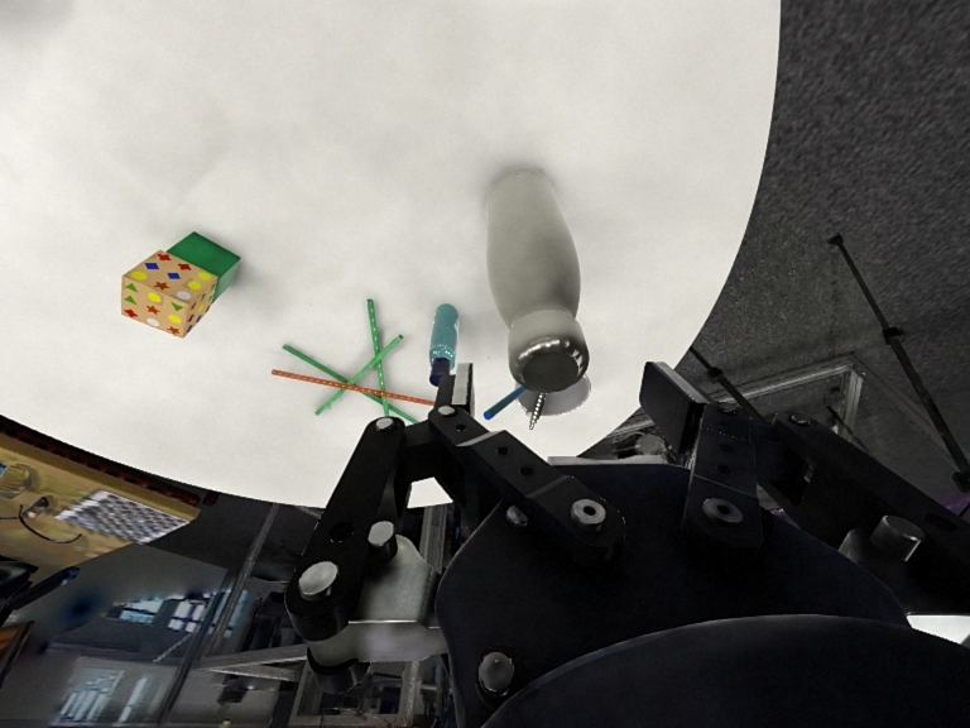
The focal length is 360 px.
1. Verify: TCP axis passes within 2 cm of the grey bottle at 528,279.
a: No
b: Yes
a
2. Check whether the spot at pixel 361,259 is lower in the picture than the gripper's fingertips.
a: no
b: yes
a
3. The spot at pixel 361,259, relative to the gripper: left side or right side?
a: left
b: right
a
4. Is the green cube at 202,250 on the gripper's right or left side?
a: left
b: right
a
